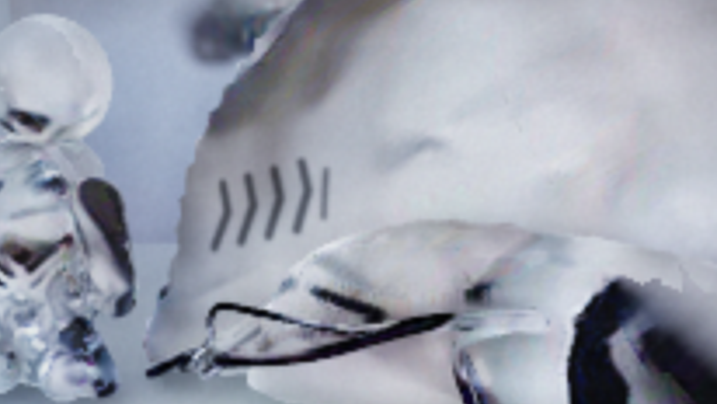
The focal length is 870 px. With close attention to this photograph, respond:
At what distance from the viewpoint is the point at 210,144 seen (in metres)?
0.525

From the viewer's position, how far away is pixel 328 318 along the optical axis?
0.429 m

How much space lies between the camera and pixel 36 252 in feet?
1.456

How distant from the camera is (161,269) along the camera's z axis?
2.218 ft

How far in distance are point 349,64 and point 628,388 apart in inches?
9.38

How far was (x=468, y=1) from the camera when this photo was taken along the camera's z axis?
55.3 centimetres

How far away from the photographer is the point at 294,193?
50.2cm

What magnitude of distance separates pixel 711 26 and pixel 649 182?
107mm

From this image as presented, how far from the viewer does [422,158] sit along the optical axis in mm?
507

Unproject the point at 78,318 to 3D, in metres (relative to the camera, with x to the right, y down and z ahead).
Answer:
(-0.154, 0.064, 0.459)

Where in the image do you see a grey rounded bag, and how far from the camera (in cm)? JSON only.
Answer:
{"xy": [450, 249], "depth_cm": 43.3}

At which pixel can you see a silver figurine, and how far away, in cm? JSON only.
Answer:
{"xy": [40, 200], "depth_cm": 43.7}

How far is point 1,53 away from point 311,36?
0.198m

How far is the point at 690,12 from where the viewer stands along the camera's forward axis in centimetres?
55.2

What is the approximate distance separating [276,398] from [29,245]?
0.157 meters

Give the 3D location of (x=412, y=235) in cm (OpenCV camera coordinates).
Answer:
(2.5, 1.7, 44.2)
